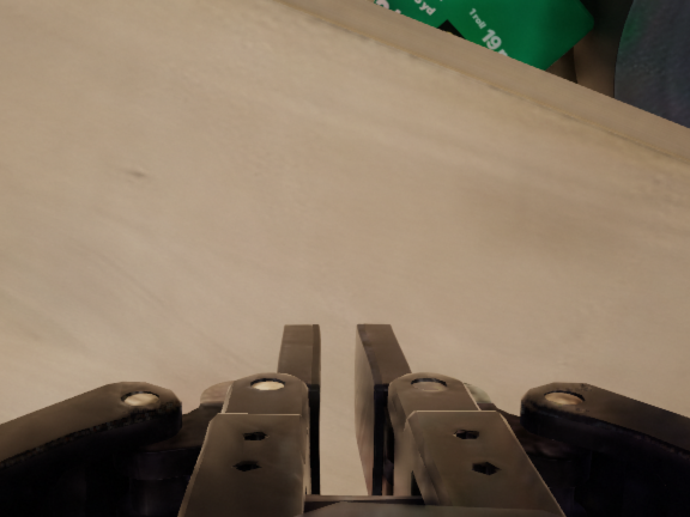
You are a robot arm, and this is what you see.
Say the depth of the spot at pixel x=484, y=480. 9.5 centimetres.
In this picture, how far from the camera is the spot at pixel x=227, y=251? 23.6 centimetres.
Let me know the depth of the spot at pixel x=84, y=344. 24.9 centimetres.
